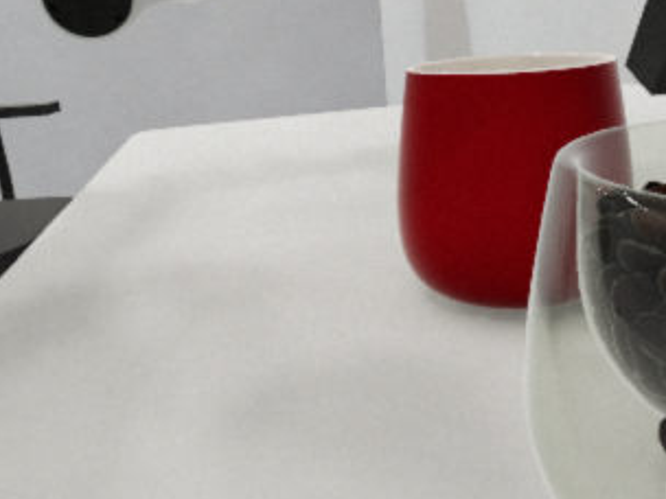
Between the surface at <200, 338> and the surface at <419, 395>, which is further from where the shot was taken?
the surface at <200, 338>

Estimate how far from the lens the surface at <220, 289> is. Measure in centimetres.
about 29.1 cm

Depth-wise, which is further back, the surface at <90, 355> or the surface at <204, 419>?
the surface at <90, 355>

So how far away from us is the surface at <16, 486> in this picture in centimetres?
about 18.3 cm

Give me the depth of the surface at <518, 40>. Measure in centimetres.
about 116.9 cm

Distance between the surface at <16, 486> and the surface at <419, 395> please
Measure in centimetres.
about 10.5 cm

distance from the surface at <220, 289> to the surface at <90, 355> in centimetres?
about 6.0 cm

